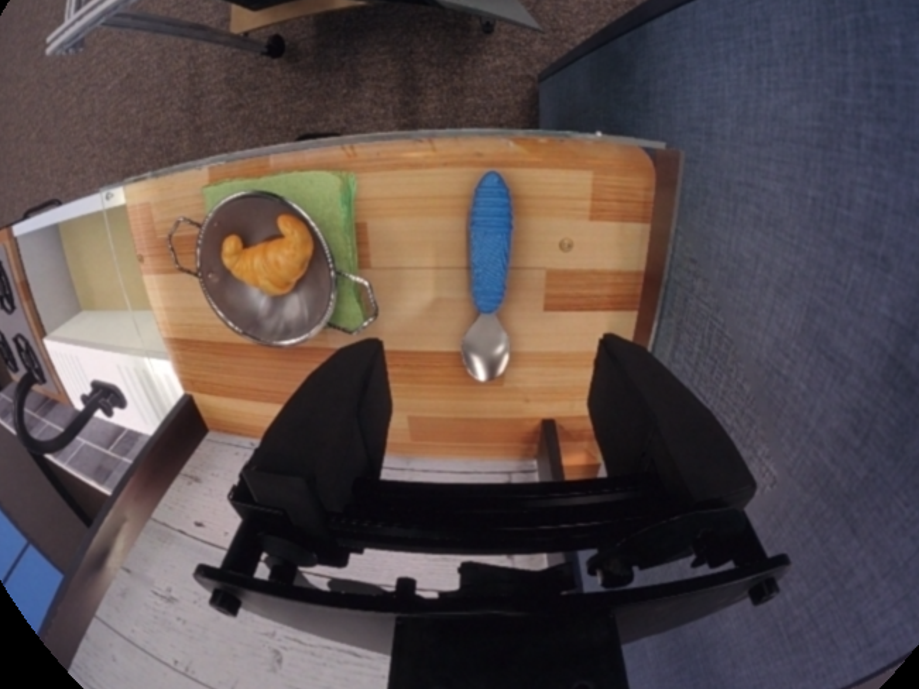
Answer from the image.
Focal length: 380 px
To be aimed dead at pixel (x=731, y=393), I should move in my camera view down.
The lateral and vertical move bringing the gripper in line with pixel (x=802, y=62) is 13.3 cm to the right and 10.9 cm up.
Lining the jaws up with pixel (x=576, y=559) requires a translation of 5.1 cm to the right and 14.7 cm down.
The separation between the fingertips and the orange toy croissant measures 15.3 cm.
Along the tool axis, pixel (x=802, y=62) sits beyond the tool tip by 5.2 cm.
Counting only the direction the gripper points, pixel (x=731, y=393) is ahead of the jaw tips by 6.0 cm.
To be in line with pixel (x=731, y=393), the fingertips should slide 13.8 cm to the right.
